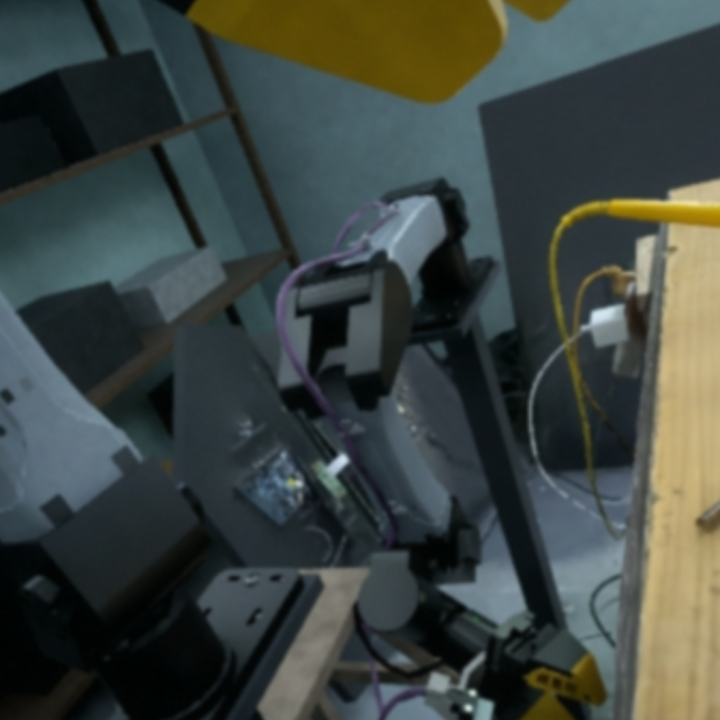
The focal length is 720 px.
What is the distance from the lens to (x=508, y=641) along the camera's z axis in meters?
0.596

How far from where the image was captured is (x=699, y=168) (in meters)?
1.654

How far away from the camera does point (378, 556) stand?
0.613 m

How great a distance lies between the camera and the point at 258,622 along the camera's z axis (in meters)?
0.439

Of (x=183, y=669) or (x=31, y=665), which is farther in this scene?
(x=31, y=665)

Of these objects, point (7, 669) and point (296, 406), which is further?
point (7, 669)

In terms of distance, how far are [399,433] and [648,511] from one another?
22.9 centimetres

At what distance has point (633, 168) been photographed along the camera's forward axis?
1.726 metres

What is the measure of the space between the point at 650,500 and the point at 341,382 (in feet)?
0.854

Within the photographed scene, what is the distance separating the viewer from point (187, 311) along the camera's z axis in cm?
226.4

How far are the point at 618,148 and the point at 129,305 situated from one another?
56.28 inches

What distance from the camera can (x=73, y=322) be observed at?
6.050 ft

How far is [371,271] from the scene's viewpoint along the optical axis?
59.4cm

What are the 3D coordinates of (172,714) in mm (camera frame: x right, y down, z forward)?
(-101, 191, 378)

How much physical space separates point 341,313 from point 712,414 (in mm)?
299

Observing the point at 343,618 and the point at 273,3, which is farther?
the point at 343,618

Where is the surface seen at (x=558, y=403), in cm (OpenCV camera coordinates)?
(53.3, 11.9, 188.7)

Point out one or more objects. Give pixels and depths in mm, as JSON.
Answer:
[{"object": "yellow soldering iron", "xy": [661, 208], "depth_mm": 632}, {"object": "white charger", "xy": [603, 326], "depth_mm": 987}]
